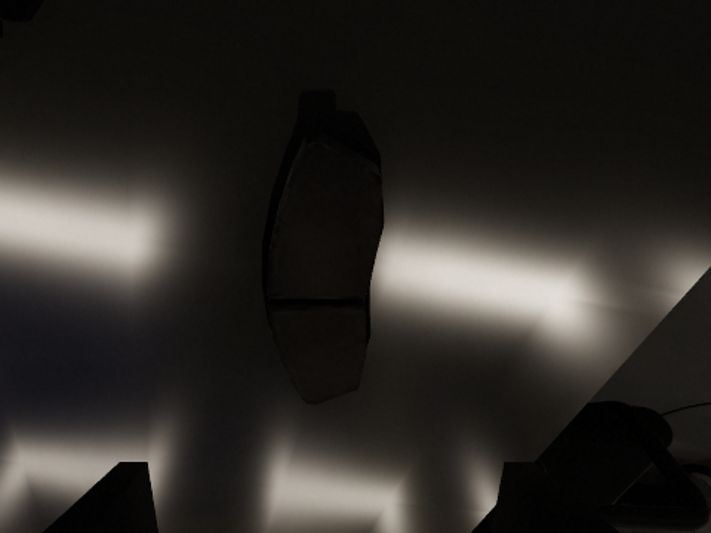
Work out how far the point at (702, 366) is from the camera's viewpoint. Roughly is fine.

~146 centimetres.

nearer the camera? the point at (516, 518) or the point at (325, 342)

The point at (516, 518).

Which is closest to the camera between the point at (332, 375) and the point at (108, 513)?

The point at (108, 513).

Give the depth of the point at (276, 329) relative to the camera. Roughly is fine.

~13 centimetres.

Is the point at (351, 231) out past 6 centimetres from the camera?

Yes.

